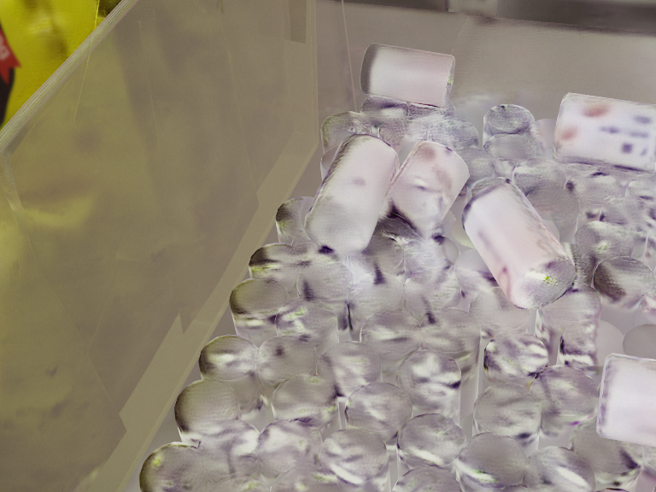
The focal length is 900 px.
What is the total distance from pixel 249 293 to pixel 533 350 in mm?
96

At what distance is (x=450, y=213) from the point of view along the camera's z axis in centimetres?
32.9

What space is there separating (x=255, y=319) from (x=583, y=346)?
0.349ft

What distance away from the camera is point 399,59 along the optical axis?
365 mm

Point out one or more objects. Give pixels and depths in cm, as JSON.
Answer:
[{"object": "clear plastic bin", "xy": [25, 114], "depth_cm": 20.5}]

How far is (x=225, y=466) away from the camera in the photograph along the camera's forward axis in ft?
0.853

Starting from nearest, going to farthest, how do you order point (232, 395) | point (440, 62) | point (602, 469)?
point (602, 469) → point (232, 395) → point (440, 62)

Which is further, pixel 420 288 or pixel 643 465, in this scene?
pixel 420 288

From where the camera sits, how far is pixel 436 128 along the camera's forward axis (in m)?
0.366

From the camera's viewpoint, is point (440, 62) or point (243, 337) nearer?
point (243, 337)

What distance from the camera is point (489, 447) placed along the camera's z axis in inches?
10.12

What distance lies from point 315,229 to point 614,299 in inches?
4.07

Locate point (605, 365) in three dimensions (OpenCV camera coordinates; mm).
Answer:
(80, 34, 257)

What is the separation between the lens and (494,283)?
302 mm

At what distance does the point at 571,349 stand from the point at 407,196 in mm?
77

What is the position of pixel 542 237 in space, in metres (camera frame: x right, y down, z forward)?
(0.068, -0.003, 0.284)

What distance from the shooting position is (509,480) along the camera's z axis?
24.9 centimetres

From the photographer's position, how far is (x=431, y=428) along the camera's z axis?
0.868 feet
